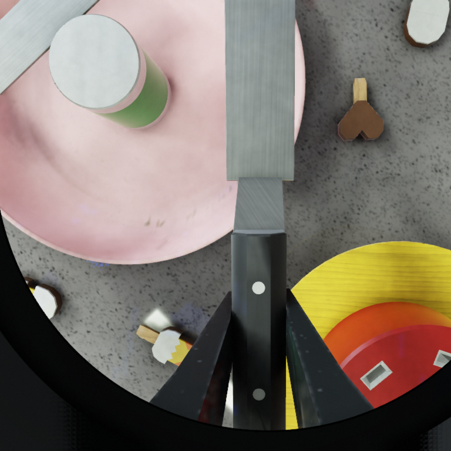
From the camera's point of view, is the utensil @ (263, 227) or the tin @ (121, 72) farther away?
The tin lies farther out.
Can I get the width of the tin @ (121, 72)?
Just about 4.6 cm.
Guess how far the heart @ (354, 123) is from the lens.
Looks like 23.2 cm.
